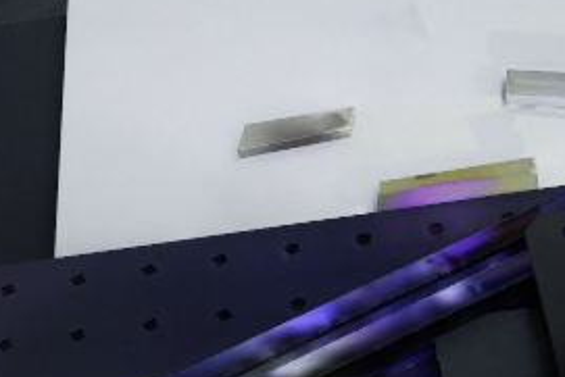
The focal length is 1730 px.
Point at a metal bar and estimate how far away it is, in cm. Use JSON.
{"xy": [459, 180], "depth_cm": 62.4}
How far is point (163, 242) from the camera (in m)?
0.619
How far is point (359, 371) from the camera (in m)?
0.539
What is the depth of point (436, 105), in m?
0.662
